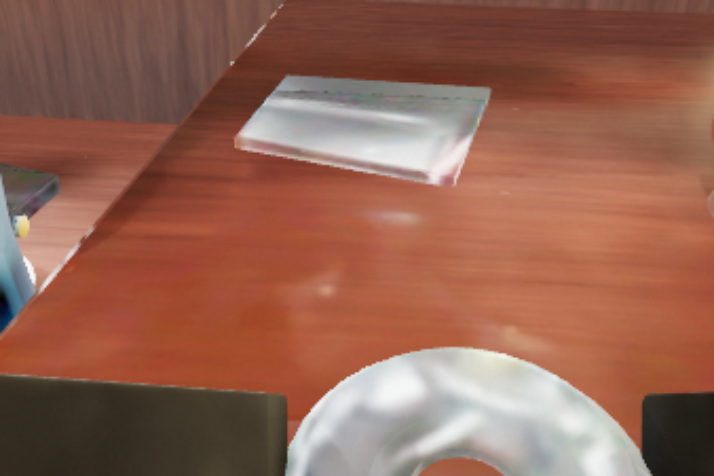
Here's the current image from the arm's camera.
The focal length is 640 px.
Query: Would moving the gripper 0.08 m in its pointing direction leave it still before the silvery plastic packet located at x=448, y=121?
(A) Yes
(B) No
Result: (A) Yes
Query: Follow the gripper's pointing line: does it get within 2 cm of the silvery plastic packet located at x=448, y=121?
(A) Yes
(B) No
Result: (B) No
